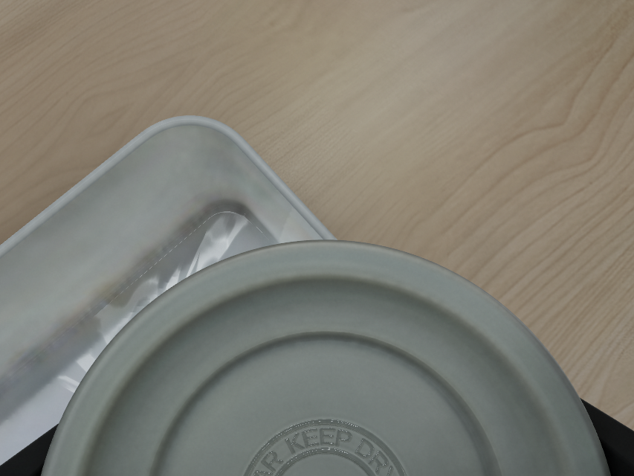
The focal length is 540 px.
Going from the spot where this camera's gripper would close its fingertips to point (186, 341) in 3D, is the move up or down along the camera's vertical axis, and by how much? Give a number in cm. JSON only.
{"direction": "up", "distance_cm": 1.8}

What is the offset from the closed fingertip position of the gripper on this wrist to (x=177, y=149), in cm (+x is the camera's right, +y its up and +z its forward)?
(-5.8, 6.9, 11.3)

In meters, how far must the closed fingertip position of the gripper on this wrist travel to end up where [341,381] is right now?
0.03

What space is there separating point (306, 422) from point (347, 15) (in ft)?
0.92

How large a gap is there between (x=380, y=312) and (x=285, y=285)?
0.01m

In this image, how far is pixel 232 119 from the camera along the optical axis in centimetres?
30.0

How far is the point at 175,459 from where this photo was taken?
8.0 cm

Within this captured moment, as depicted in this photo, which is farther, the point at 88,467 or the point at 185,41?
the point at 185,41

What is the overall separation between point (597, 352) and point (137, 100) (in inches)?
11.10

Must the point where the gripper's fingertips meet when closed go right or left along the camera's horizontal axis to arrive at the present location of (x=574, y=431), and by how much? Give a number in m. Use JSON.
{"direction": "right", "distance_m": 0.034}

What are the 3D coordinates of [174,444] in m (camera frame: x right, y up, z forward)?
(-0.021, -0.031, 0.081)

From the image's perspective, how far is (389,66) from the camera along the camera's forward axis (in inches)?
12.06

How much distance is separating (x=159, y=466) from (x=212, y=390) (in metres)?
0.01

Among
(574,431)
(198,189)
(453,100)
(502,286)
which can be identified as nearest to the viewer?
(574,431)

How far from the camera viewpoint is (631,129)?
299 millimetres

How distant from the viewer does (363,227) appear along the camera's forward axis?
0.29 m

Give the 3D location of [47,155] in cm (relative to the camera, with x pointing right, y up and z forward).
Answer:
(-14.8, 4.6, 29.6)

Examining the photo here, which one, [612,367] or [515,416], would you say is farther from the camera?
[612,367]

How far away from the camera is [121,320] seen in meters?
0.28

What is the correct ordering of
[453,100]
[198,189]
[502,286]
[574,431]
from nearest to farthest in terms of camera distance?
[574,431] → [198,189] → [502,286] → [453,100]

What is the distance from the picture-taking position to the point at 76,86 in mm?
304

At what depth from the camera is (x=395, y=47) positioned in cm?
30.9

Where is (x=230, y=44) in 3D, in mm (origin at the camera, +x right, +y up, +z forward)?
(-50, 111, 309)

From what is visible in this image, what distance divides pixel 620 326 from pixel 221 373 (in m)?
0.26

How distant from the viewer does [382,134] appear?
298 mm

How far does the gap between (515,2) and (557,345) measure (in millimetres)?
197

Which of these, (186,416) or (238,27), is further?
(238,27)
